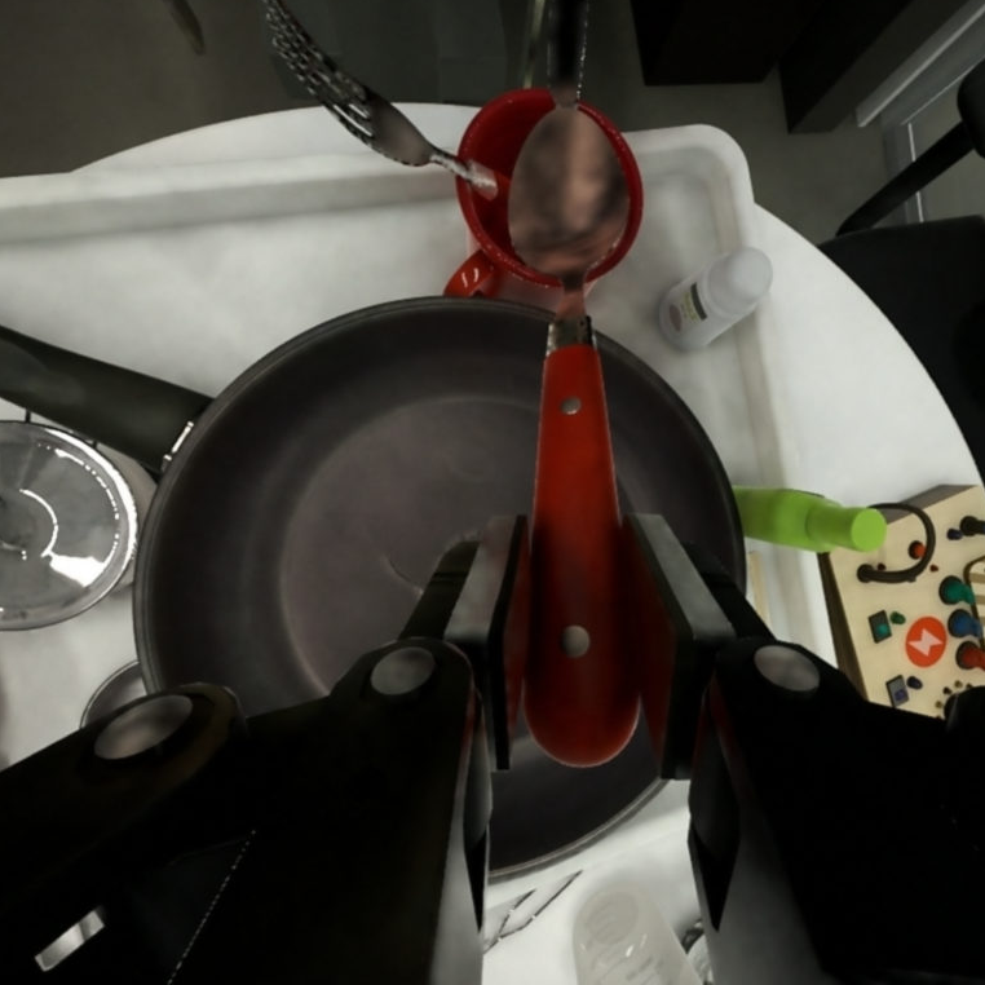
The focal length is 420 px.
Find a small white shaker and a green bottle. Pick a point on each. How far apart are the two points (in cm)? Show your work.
Small white shaker: at (734, 292), depth ≈ 23.3 cm
Green bottle: at (798, 516), depth ≈ 22.2 cm
Offset in the image plane ≈ 12.6 cm
Depth offset = 23.3 - 22.2 = 1.1 cm
Distance = √(offset in the image plane² + depth offset²) = √(12.6² + 1.1²) = 12.6 cm
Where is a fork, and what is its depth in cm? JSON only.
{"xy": [391, 140], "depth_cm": 16.2}
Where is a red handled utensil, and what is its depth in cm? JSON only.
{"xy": [581, 506], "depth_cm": 8.0}
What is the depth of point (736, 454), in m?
0.311
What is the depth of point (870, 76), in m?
0.978
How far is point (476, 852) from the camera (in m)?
0.042
